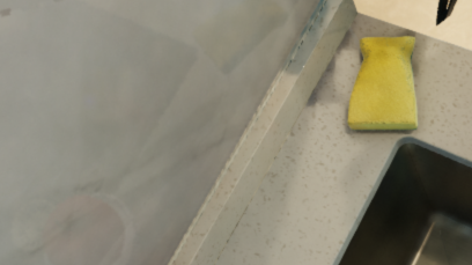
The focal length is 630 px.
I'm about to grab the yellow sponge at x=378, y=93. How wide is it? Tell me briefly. The yellow sponge at x=378, y=93: about 55 mm.
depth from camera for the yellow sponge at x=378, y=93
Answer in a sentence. The camera is 571 mm from the yellow sponge at x=378, y=93.
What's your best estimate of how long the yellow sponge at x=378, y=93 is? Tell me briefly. Maybe 90 mm.
